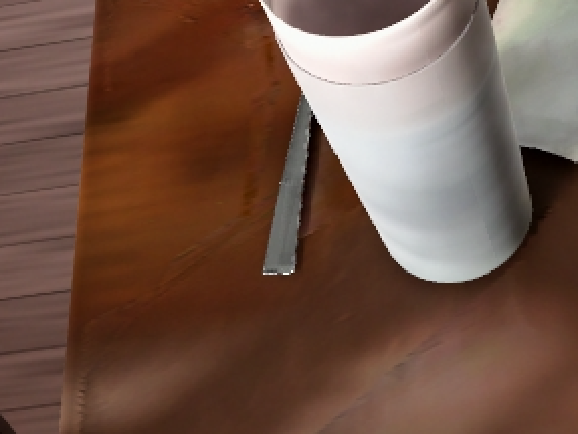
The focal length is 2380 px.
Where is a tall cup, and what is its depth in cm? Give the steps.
Location: (445, 184)
Endpoints: (344, 167), (509, 105)
Size in pixels = sqrt((509 - 344)^2 + (167 - 105)^2) = 176 px
Physical size ≈ 7.7 cm
Distance = focal length * physical size / size in pixels = 2380 * 7.7 / 176 = 104.1 cm
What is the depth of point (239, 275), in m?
1.131
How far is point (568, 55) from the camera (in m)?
1.154
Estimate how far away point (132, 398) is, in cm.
110.3
